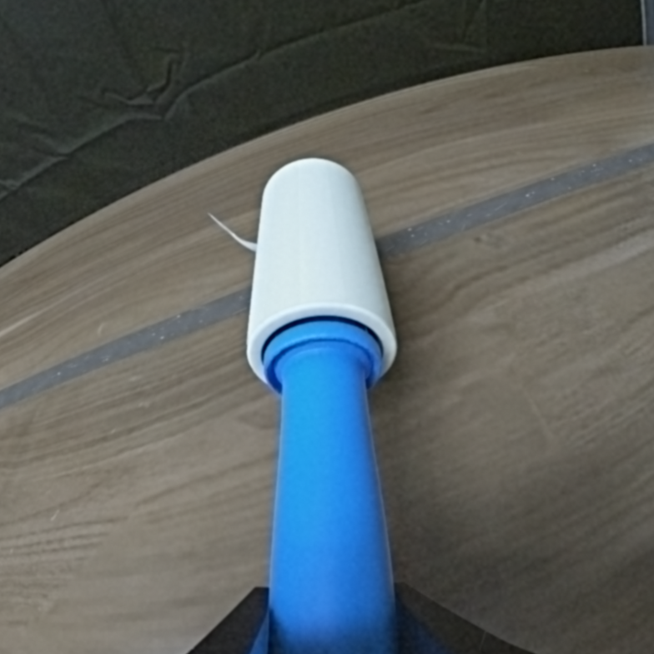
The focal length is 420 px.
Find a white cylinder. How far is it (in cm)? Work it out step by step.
Pixel: (302, 220)
Opposite edges: (254, 271), (373, 240)
Apparent span = √((373 − 254)² + (271 − 240)²) = 123 px
Physical span ≈ 4.7 cm
Depth = focal length × physical span ÷ apparent span = 420 × 4.7 ÷ 123 = 16.0 cm
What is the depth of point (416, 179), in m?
0.285
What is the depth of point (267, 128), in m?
0.460
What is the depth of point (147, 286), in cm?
30.3
